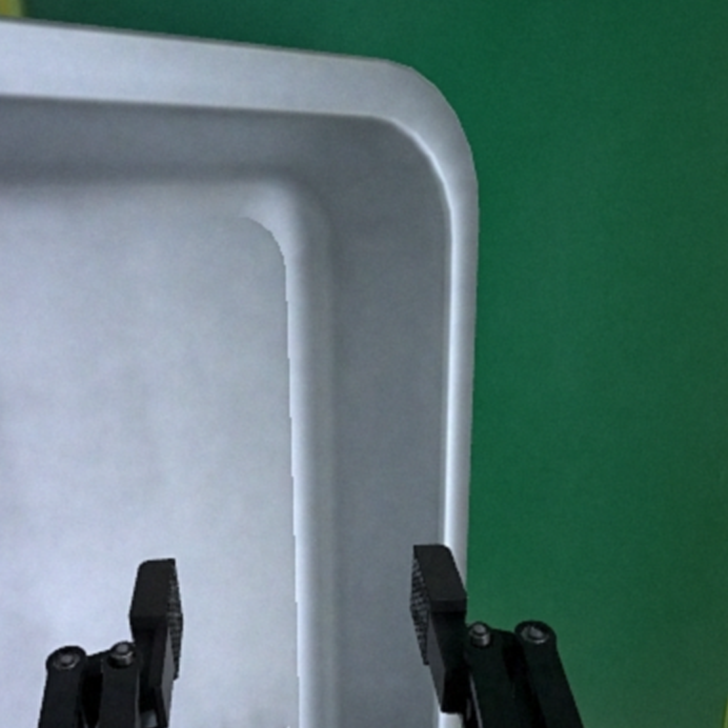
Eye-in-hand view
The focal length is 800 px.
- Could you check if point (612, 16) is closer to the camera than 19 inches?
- Yes.
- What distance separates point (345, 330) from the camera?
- 9.9 inches.
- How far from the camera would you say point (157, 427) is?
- 8.6 inches.
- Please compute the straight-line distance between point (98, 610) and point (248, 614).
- 2.2 inches.
